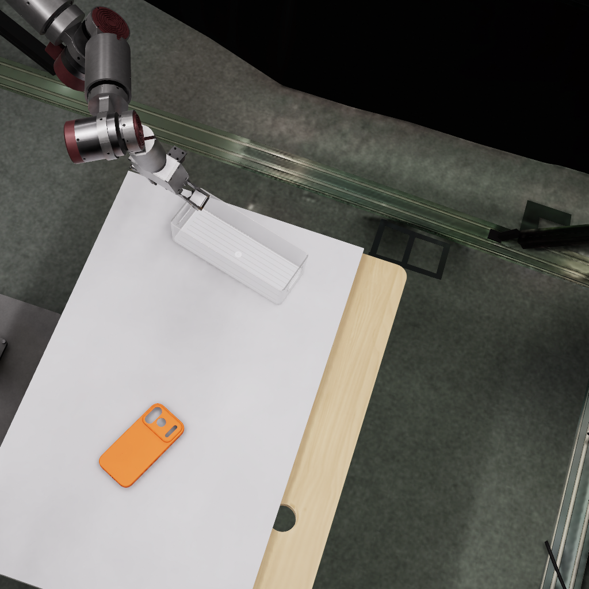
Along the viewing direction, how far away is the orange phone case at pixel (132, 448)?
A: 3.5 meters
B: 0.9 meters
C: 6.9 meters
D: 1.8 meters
D
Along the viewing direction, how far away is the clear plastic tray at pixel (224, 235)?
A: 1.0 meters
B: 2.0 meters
B
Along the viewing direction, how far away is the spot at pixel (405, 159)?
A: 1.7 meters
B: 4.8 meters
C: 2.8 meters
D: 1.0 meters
C
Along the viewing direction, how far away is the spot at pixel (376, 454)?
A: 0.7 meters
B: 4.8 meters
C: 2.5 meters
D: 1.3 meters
C
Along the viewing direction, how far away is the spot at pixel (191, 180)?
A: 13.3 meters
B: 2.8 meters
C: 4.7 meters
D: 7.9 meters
B
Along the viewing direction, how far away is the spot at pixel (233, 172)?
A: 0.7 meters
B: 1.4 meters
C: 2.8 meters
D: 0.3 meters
C
